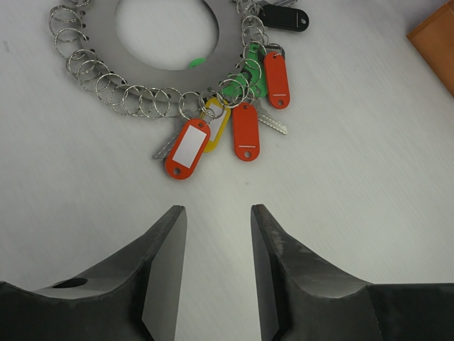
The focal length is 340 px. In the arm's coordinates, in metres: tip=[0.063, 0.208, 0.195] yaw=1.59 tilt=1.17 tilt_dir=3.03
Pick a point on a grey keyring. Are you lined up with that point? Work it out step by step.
Grey keyring: pixel (104, 24)
Going straight down, the gripper lands at: (179, 230)
Error right in the picture ≈ -0.063 m
Error up in the picture ≈ 0.156 m
Picture right, in the arm's axes = (cos(yaw), sin(yaw)) = (cos(1.59), sin(1.59)) = (-0.019, 1.000)
Picture up, in the arm's axes = (-sin(yaw), cos(yaw)) = (-1.000, -0.019)
Move = error right × picture right + error up × picture up = -0.063 × (-0.019, 1.000) + 0.156 × (-1.000, -0.019) = (-0.155, -0.066) m
Target = tip + move = (0.063, 0.208) + (-0.155, -0.066) = (-0.092, 0.142) m
Distance to move = √((-0.155)² + (-0.066)²) = 0.168 m
Lined up (within 0.02 m)? 0.168 ≥ 0.02, so no
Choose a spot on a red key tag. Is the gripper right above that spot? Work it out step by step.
Red key tag: pixel (243, 117)
Going straight down, the gripper lands at: (179, 230)
Error right in the picture ≈ 0.049 m
Error up in the picture ≈ 0.090 m
Picture right, in the arm's axes = (cos(yaw), sin(yaw)) = (cos(1.59), sin(1.59)) = (-0.019, 1.000)
Picture up, in the arm's axes = (-sin(yaw), cos(yaw)) = (-1.000, -0.019)
Move = error right × picture right + error up × picture up = 0.049 × (-0.019, 1.000) + 0.090 × (-1.000, -0.019) = (-0.091, 0.047) m
Target = tip + move = (0.063, 0.208) + (-0.091, 0.047) = (-0.028, 0.255) m
Distance to move = √((-0.091)² + 0.047²) = 0.102 m
Lined up (within 0.02 m)? 0.102 ≥ 0.02, so no
